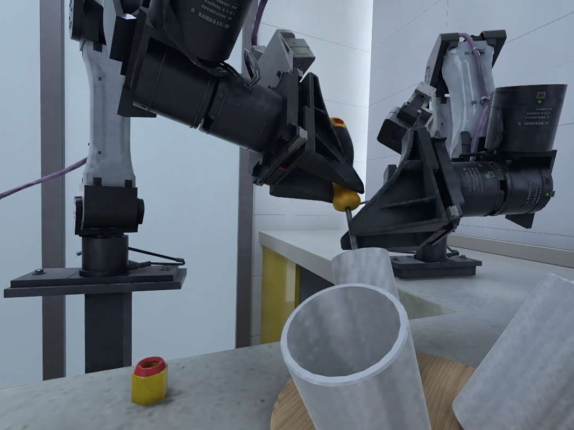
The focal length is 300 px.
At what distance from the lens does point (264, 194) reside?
1471 millimetres

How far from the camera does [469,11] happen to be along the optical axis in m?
1.053

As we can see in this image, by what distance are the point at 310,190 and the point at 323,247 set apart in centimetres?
72.4

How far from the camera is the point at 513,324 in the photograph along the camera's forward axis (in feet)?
0.565

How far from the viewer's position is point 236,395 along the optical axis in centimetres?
23.8

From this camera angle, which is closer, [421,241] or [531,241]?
[421,241]

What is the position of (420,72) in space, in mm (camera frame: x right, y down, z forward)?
(586, -623, 1279)

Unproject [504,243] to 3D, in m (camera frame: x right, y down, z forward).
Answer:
(0.693, 0.091, 0.910)

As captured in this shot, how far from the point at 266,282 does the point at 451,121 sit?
1090 millimetres

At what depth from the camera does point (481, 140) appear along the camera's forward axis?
0.326 metres

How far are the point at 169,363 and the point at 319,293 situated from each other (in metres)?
0.212

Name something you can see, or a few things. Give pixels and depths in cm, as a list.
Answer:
- hexagonal bush (153, 372): 23.0 cm

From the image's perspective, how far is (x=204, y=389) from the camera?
0.809ft

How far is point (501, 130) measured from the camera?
0.270 meters

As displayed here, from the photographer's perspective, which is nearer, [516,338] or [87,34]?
[516,338]

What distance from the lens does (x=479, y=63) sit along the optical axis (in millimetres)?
400

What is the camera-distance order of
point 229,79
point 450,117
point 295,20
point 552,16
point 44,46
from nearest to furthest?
point 229,79 < point 450,117 < point 552,16 < point 44,46 < point 295,20

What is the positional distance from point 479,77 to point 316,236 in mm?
972
